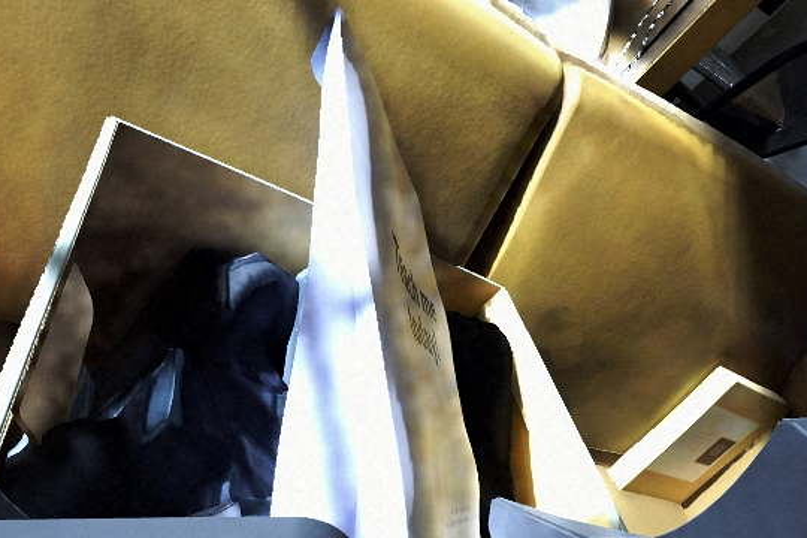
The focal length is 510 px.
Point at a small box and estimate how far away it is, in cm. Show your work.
Position in the image: (694, 428)
Opposite edges: (640, 494), (758, 385)
Apparent size = sqrt((758 - 640)**2 + (494 - 385)**2) = 161 px
Physical size ~ 23.3 cm
Distance = focal length * physical size / apparent size = 510 * 23.3 / 161 = 73.8 cm
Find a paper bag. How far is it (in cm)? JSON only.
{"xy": [365, 383], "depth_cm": 21.5}
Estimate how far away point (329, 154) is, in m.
0.260
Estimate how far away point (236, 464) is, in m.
0.302
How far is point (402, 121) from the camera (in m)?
0.449
